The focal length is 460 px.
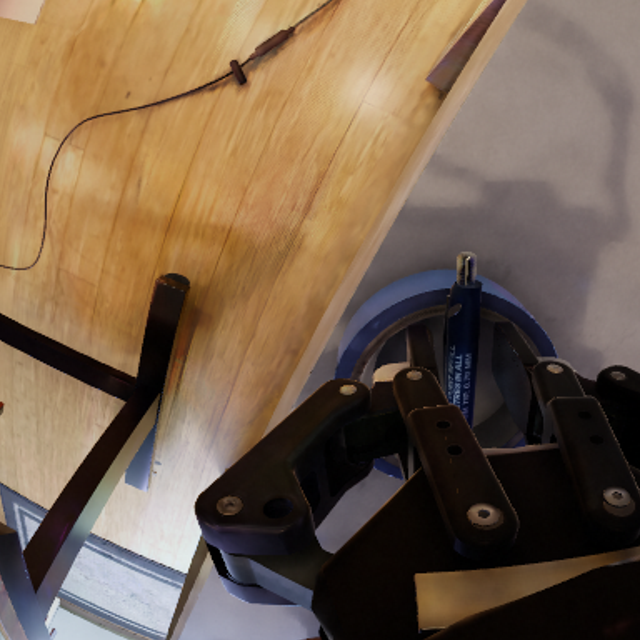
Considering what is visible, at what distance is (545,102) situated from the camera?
0.149 meters

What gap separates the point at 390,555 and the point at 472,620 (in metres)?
0.033

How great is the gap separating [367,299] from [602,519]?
13.8cm

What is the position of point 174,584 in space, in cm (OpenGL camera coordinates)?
(-59.9, -100.0, -150.4)

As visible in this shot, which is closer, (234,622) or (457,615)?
(457,615)

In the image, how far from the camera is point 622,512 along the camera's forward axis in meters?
0.060

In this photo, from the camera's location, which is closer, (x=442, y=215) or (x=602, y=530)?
(x=602, y=530)

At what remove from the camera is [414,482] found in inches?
3.36

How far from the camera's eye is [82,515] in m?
0.651

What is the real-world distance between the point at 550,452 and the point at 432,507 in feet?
0.103

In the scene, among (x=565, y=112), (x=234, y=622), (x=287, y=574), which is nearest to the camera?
(x=287, y=574)

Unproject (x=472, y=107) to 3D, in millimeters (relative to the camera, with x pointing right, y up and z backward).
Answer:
(56, 82, -154)

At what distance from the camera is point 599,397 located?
4.25 inches

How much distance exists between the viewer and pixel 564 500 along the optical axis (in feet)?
0.240

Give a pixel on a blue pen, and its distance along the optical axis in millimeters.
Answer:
(467, 354), 153 millimeters

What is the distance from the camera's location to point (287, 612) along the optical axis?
0.950 ft

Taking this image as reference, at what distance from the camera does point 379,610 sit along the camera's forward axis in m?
0.059

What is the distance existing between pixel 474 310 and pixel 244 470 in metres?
0.094
